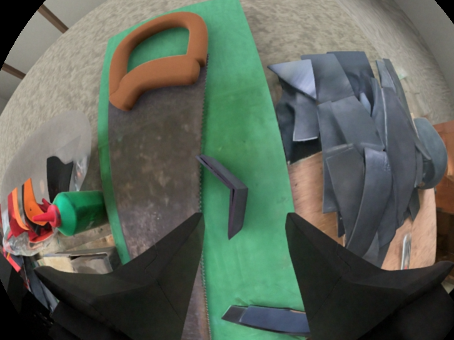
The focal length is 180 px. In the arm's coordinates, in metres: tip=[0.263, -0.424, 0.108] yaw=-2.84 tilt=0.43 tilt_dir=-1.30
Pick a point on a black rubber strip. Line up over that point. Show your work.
Black rubber strip: pixel (237, 205)
Spot straight below the gripper: (241, 204)
Error right in the picture ≈ -0.003 m
Error up in the picture ≈ 0.000 m
Picture right, in the arm's axes = (cos(yaw), sin(yaw)) = (cos(-2.84), sin(-2.84)) = (-0.955, -0.297)
Picture up, in the arm's axes = (-sin(yaw), cos(yaw)) = (0.297, -0.955)
Move = error right × picture right + error up × picture up = -0.003 × (-0.955, -0.297) + 0.000 × (0.297, -0.955) = (0.003, 0.001) m
New position = tip + move = (0.263, -0.424) + (0.003, 0.001) = (0.266, -0.423) m
Length of the move = √(0.003² + 0.001²) = 0.003 m
Lined up to begin with (within 0.02 m)? 0.003 < 0.02, so yes
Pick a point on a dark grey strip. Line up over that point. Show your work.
Dark grey strip: pixel (379, 199)
Spot straight below the gripper: (241, 204)
Error right in the picture ≈ 0.134 m
Error up in the picture ≈ 0.003 m
Picture right, in the arm's axes = (cos(yaw), sin(yaw)) = (cos(-2.84), sin(-2.84)) = (-0.955, -0.297)
Picture up, in the arm's axes = (-sin(yaw), cos(yaw)) = (0.297, -0.955)
Move = error right × picture right + error up × picture up = 0.134 × (-0.955, -0.297) + 0.003 × (0.297, -0.955) = (-0.127, -0.043) m
New position = tip + move = (0.263, -0.424) + (-0.127, -0.043) = (0.136, -0.467) m
Length of the move = √((-0.127)² + (-0.043)²) = 0.134 m
Lined up to begin with (within 0.02 m)? 0.134 ≥ 0.02, so no
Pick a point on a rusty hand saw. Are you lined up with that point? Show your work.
Rusty hand saw: pixel (156, 160)
Spot straight below the gripper: (241, 204)
Error right in the picture ≈ -0.093 m
Error up in the picture ≈ 0.042 m
Picture right, in the arm's axes = (cos(yaw), sin(yaw)) = (cos(-2.84), sin(-2.84)) = (-0.955, -0.297)
Picture up, in the arm's axes = (-sin(yaw), cos(yaw)) = (0.297, -0.955)
Move = error right × picture right + error up × picture up = -0.093 × (-0.955, -0.297) + 0.042 × (0.297, -0.955) = (0.101, -0.012) m
New position = tip + move = (0.263, -0.424) + (0.101, -0.012) = (0.364, -0.436) m
Length of the move = √(0.101² + (-0.012)²) = 0.102 m
Lined up (within 0.02 m)? 0.102 ≥ 0.02, so no
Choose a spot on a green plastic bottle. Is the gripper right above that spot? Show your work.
Green plastic bottle: pixel (84, 204)
Spot straight below the gripper: (241, 204)
Error right in the picture ≈ -0.185 m
Error up in the picture ≈ -0.008 m
Picture right, in the arm's axes = (cos(yaw), sin(yaw)) = (cos(-2.84), sin(-2.84)) = (-0.955, -0.297)
Picture up, in the arm's axes = (-sin(yaw), cos(yaw)) = (0.297, -0.955)
Move = error right × picture right + error up × picture up = -0.185 × (-0.955, -0.297) + (-0.008) × (0.297, -0.955) = (0.174, 0.063) m
New position = tip + move = (0.263, -0.424) + (0.174, 0.063) = (0.437, -0.361) m
Length of the move = √(0.174² + 0.063²) = 0.185 m
Lined up (within 0.02 m)? 0.185 ≥ 0.02, so no
